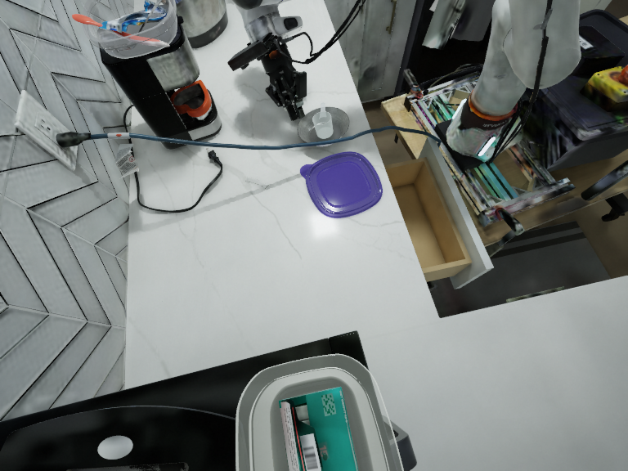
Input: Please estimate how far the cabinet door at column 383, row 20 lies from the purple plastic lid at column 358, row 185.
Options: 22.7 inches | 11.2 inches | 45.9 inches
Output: 45.9 inches
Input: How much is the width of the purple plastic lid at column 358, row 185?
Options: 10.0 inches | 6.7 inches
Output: 6.7 inches
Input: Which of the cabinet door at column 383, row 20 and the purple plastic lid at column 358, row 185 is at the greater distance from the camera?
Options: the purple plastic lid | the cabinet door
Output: the cabinet door
